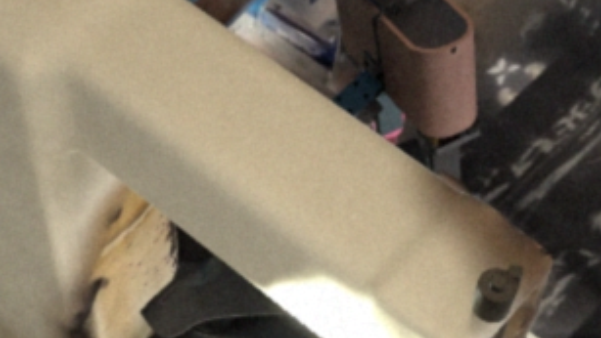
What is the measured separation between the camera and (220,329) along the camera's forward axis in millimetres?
1064

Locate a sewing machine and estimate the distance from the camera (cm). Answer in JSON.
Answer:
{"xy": [30, 71], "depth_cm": 75.2}

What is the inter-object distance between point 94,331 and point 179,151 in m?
0.325

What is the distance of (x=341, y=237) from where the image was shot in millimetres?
693

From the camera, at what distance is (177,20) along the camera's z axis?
2.505ft

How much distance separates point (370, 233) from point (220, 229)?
9.1 cm

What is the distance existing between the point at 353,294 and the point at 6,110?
0.766 feet

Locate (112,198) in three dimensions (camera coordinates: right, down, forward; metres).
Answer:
(-0.120, 0.019, 0.911)

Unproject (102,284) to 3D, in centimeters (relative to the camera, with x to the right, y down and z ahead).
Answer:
(-13.5, 7.9, 97.7)

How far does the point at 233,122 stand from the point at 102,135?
0.278ft

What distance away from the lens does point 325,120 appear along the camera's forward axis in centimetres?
73.1

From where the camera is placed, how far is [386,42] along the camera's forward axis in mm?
1004

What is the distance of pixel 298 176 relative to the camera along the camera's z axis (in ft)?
2.335

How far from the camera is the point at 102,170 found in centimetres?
87.8

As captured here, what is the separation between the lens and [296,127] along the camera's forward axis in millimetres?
728
